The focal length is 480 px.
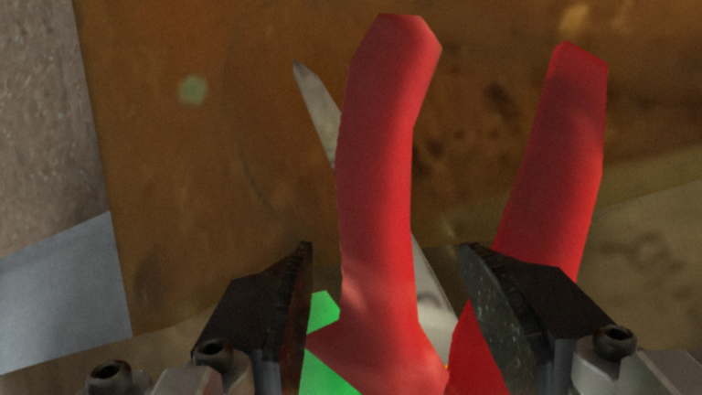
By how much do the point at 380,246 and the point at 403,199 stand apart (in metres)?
0.017

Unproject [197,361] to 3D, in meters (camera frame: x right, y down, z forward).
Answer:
(-0.021, 0.022, 0.065)

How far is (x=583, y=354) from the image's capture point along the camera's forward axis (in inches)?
2.62

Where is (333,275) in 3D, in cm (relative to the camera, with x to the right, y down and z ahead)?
(-0.7, 3.0, 18.0)

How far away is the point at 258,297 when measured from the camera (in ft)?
0.295

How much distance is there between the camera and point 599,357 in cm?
6.6

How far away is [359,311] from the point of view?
0.497 feet

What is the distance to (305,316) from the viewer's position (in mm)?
109

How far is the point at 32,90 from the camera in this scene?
0.936m

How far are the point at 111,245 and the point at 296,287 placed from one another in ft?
1.594

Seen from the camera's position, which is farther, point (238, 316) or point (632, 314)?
point (632, 314)

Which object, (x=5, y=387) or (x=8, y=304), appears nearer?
(x=5, y=387)

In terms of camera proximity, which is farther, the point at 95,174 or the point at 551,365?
the point at 95,174

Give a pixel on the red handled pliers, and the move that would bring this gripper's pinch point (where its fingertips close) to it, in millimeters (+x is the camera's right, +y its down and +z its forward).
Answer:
[381,336], offset (0, 27, 16)

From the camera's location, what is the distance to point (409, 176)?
0.155 meters

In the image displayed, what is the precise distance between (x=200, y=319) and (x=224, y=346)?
0.140 metres

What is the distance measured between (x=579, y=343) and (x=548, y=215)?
89 millimetres

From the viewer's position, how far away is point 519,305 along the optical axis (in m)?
0.086
